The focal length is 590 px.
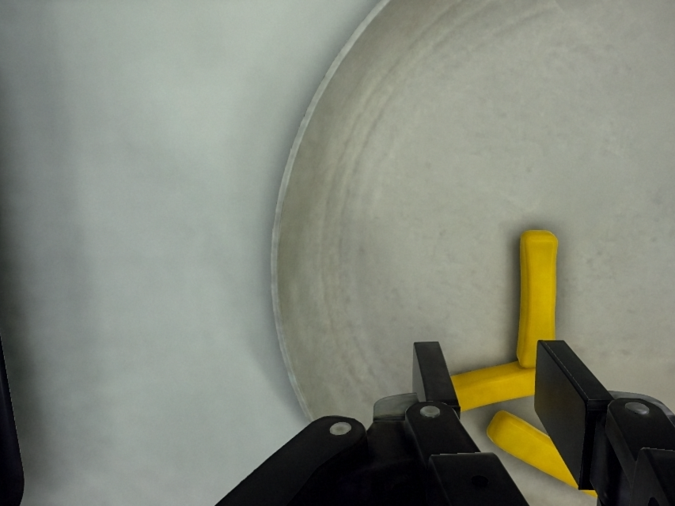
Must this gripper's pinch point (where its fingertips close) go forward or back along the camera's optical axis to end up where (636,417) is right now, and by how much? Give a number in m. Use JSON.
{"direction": "back", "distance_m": 0.051}

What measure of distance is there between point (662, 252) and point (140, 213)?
0.201 m

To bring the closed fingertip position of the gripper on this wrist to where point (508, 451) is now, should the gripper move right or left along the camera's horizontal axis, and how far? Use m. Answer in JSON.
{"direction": "right", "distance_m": 0.027}

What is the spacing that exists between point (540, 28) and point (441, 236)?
0.081 metres

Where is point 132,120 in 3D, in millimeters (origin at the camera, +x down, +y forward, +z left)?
(-50, 224, 77)

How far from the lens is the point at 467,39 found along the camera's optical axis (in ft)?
0.679

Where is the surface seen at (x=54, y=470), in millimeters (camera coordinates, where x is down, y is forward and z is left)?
(97, 265, 126)

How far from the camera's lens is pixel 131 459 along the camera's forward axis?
10.32 inches

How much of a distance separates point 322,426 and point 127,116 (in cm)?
15.7

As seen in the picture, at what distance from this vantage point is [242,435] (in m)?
0.257

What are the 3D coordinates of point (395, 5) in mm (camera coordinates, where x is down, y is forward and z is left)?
(-76, 181, -18)

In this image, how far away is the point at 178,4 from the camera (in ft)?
0.697

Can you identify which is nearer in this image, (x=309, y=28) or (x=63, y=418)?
(x=309, y=28)

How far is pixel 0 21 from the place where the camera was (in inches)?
8.50

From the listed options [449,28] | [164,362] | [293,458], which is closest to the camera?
[293,458]

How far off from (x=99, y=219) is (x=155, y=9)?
0.082 metres

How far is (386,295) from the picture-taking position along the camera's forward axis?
23.4 cm

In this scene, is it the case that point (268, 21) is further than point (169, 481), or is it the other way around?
point (169, 481)

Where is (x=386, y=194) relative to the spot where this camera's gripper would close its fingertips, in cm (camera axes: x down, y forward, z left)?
(-5.6, 5.9, 2.3)

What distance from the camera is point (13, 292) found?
243 mm

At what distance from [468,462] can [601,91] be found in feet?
0.538

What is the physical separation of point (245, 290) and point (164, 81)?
8.6 centimetres

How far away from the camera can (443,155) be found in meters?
0.218

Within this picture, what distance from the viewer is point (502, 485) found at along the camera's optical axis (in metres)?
0.089

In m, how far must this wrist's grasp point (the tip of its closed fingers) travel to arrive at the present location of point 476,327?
0.071

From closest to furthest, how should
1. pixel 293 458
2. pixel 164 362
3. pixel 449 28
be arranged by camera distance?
pixel 293 458 → pixel 449 28 → pixel 164 362

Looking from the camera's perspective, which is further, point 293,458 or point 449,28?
point 449,28
